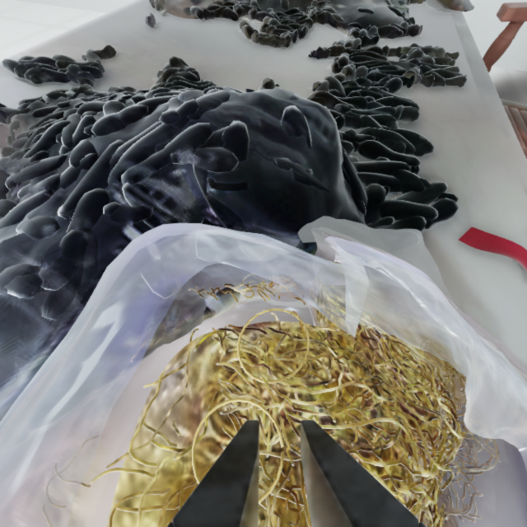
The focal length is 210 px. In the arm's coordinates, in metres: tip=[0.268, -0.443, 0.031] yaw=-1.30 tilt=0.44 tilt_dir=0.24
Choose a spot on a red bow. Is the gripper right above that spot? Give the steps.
Red bow: pixel (510, 250)
Where the gripper would land: (277, 431)
Error right in the picture ≈ 0.204 m
Error up in the picture ≈ 0.111 m
Picture right, in the arm's axes = (cos(yaw), sin(yaw)) = (cos(-1.30), sin(-1.30)) = (0.267, -0.964)
Picture up, in the arm's axes = (-sin(yaw), cos(yaw)) = (0.964, 0.267)
Move = error right × picture right + error up × picture up = 0.204 × (0.267, -0.964) + 0.111 × (0.964, 0.267) = (0.161, -0.167) m
Goal = tip + move = (0.268, -0.443) + (0.161, -0.167) = (0.429, -0.610) m
Distance to move = √(0.161² + (-0.167)²) = 0.232 m
Lined up (within 0.02 m)? 0.232 ≥ 0.02, so no
